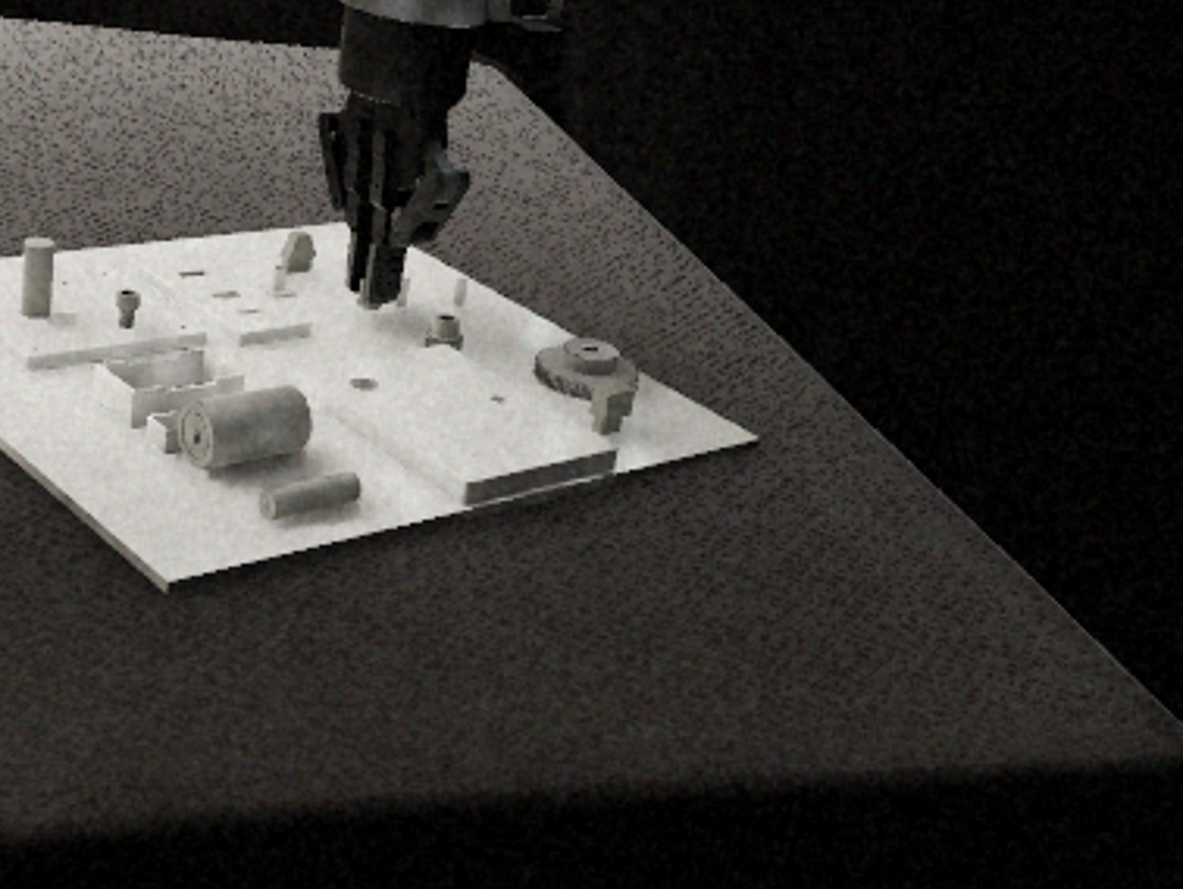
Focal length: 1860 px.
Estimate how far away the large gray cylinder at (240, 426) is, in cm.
90.2
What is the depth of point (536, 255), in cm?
131.6
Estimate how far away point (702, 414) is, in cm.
107.5
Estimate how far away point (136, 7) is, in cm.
239.8
